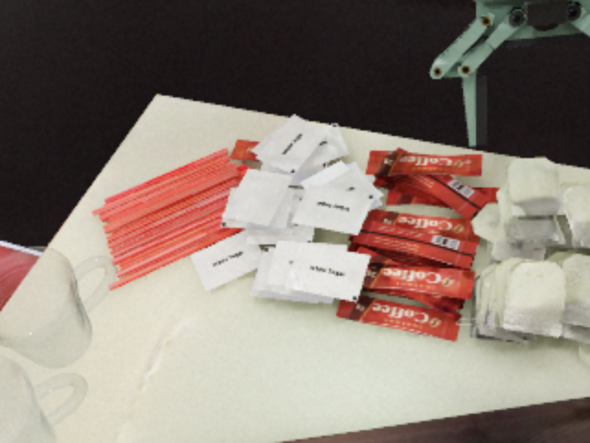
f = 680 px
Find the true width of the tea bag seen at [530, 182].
38 mm.

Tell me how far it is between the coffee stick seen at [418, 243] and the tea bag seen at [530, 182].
99 mm.

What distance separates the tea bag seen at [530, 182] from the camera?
530 mm.

